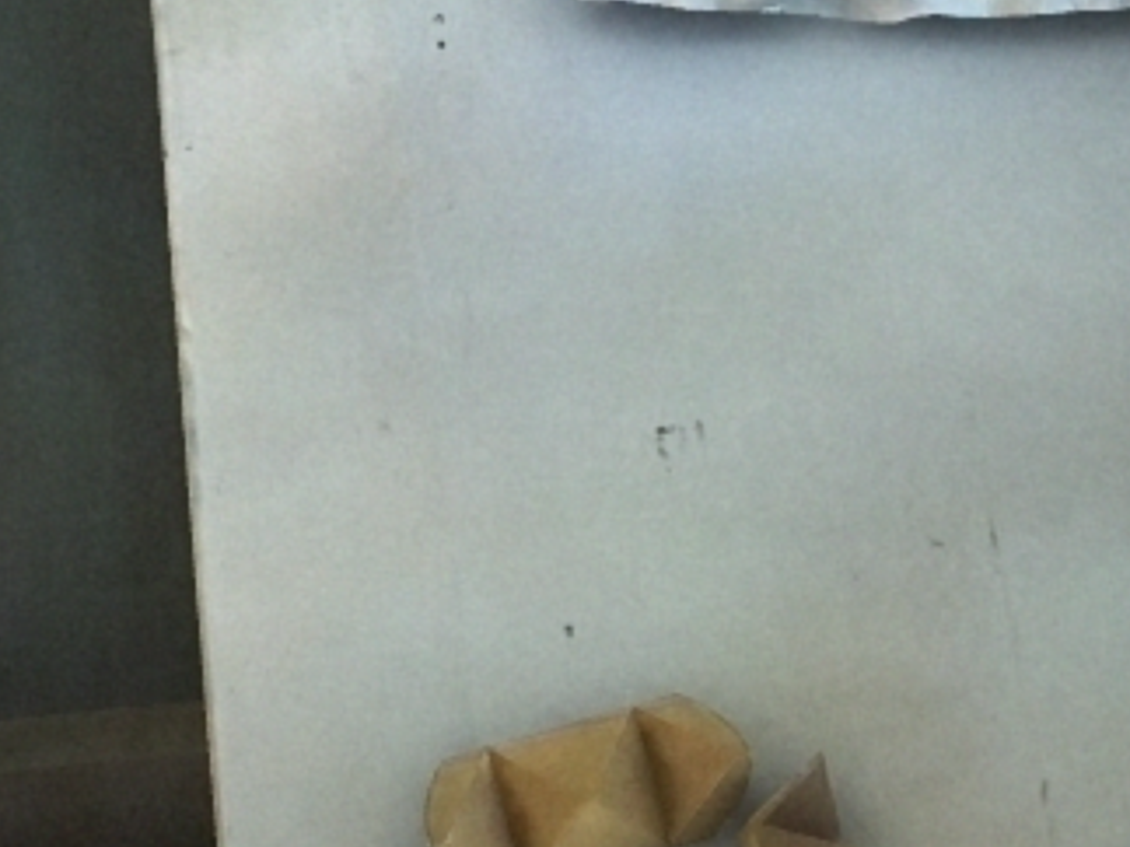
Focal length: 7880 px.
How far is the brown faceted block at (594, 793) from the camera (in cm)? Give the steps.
Physical size ≈ 7.4 cm
Endpoints: (427, 841), (748, 750)
Size in pixels = √((748 − 427)² + (841 − 750)²) = 334 px
Distance = focal length × physical size ÷ size in pixels = 7880 × 7.4 ÷ 334 = 174.6 cm
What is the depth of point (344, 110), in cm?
192.1
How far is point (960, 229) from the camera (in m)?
1.871
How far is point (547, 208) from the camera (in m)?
1.890
